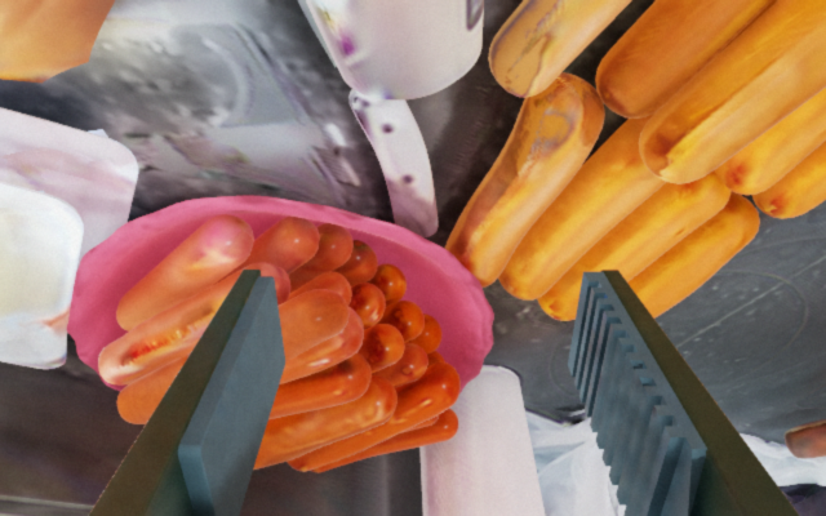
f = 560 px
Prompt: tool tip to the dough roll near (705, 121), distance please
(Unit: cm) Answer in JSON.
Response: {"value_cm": 13.7}

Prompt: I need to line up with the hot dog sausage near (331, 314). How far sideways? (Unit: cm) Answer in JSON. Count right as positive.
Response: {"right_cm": -3.7}

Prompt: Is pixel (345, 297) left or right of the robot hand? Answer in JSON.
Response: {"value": "left"}

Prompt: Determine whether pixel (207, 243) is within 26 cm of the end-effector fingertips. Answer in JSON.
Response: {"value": true}

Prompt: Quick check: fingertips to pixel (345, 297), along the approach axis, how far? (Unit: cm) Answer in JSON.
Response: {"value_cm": 13.0}

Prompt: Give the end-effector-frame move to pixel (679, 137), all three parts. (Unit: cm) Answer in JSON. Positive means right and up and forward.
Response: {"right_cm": 9.1, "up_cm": 1.0, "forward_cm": 9.8}

